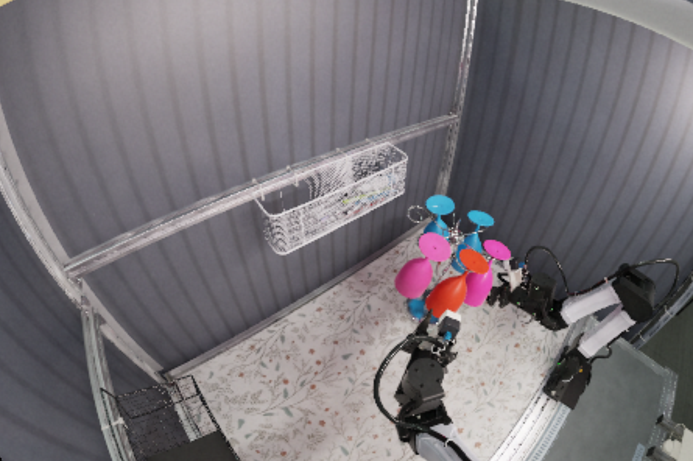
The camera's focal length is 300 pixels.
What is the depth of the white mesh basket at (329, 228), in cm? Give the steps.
Physical size ≈ 14.4 cm
Opposite edges: (324, 165), (347, 224)
Size in pixels = √((347 − 324)² + (224 − 165)²) = 63 px
Depth = focal length × physical size / size in pixels = 300 × 14.4 / 63 = 68.6 cm
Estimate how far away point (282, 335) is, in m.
0.808
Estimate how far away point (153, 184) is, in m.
0.466
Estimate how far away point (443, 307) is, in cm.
65.3
